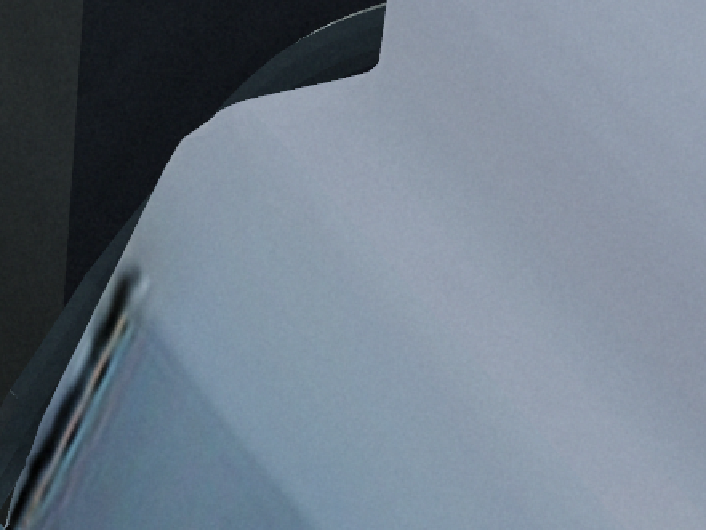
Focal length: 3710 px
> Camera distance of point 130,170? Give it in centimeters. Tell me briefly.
Point 130,170 lies at roughly 102.2 centimeters from the camera.
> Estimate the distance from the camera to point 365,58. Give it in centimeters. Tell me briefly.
The z-distance from the camera to point 365,58 is 97.0 centimeters.
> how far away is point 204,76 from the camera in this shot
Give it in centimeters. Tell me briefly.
The distance from the camera to point 204,76 is 101.4 centimeters.
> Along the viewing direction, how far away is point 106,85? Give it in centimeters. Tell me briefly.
The scene depth at point 106,85 is 99.9 centimeters.
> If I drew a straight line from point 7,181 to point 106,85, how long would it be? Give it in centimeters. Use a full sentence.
A straight line from point 7,181 to point 106,85 would be 7.2 centimeters long.
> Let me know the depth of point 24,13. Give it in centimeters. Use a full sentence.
Relative to the camera, point 24,13 sits at a depth of 101.7 centimeters.
